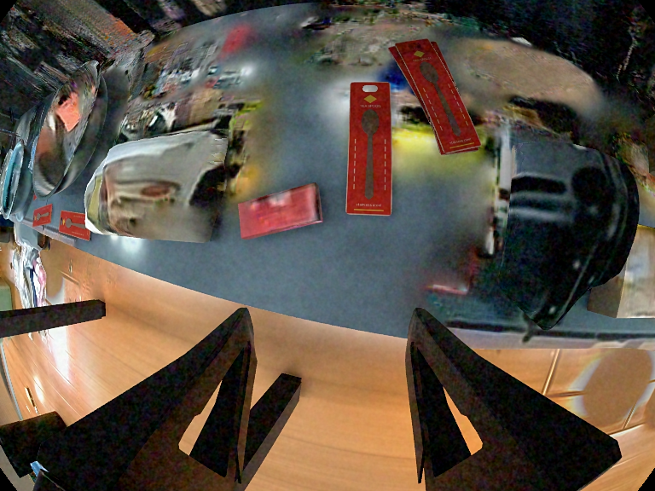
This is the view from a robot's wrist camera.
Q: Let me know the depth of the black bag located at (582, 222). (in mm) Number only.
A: 130
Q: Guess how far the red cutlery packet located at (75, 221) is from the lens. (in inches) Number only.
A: 13.6
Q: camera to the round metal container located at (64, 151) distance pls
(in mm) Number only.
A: 361
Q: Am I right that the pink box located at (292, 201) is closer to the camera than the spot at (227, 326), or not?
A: nope
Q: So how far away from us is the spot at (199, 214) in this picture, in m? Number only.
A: 0.260
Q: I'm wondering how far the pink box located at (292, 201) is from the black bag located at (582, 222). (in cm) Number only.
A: 24.2
